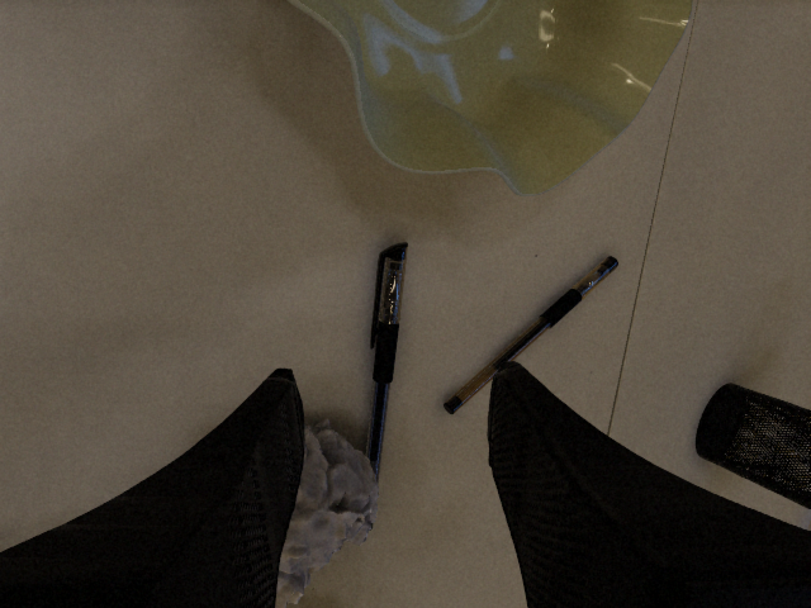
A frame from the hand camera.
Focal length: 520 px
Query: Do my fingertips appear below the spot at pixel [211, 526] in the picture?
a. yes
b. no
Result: b
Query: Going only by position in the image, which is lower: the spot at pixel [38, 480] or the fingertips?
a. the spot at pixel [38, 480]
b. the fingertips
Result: a
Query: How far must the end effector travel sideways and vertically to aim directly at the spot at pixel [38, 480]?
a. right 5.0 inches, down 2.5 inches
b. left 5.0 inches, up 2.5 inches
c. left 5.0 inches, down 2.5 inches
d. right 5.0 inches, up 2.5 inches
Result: c
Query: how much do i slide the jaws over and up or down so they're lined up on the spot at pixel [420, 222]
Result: right 0.6 inches, up 0.1 inches
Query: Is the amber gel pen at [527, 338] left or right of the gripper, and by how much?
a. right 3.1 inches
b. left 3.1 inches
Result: a
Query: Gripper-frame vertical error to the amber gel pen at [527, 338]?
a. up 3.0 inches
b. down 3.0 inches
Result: b
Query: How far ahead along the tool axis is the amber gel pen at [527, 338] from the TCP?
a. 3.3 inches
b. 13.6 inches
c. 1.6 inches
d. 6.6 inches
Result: d
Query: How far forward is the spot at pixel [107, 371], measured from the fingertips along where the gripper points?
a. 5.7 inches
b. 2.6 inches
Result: b
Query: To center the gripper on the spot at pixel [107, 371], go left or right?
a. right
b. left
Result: b
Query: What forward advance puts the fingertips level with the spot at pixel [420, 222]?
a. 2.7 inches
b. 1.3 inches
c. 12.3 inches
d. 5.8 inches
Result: d
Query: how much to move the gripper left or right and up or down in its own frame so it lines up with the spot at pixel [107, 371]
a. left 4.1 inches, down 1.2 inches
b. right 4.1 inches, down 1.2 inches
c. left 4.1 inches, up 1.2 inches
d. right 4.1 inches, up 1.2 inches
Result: a
